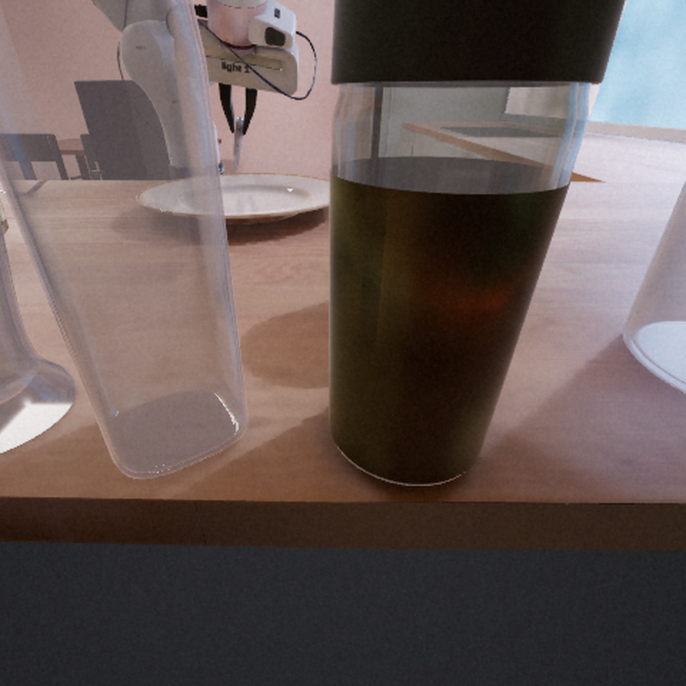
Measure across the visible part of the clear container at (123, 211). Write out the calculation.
Real size ~ 5.3 cm
Edge pixels: (25, 245), (219, 179)
Size in pixels = sqrt((219 - 25)**2 + (245 - 179)**2) = 205 px
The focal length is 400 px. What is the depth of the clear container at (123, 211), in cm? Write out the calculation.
Distance = focal length * real size / size in pixels = 400 * 5.3 / 205 = 10.3 cm
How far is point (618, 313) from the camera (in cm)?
27.1
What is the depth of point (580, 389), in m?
0.200
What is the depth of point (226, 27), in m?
0.563
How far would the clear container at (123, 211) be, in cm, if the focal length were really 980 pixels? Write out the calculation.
Distance = focal length * real size / size in pixels = 980 * 5.3 / 205 = 25.3 cm
